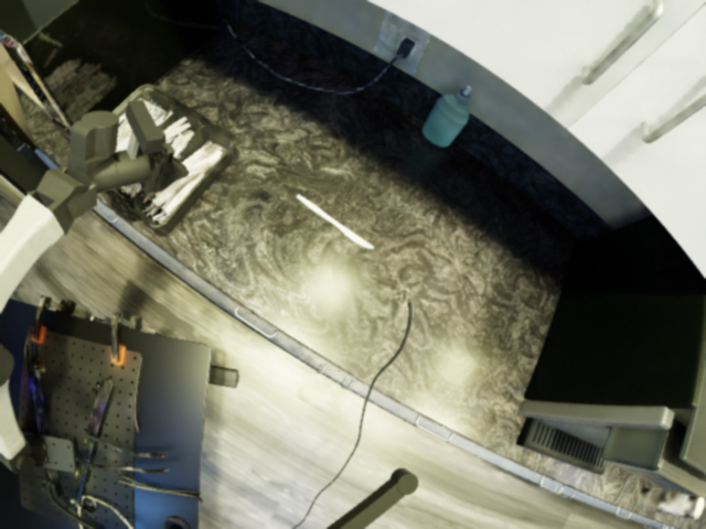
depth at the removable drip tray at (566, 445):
26 inches
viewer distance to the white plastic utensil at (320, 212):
29 inches
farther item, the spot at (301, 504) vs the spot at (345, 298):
the spot at (301, 504)
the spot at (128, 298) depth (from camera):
52 inches
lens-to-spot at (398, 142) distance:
33 inches
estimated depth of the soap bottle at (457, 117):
29 inches
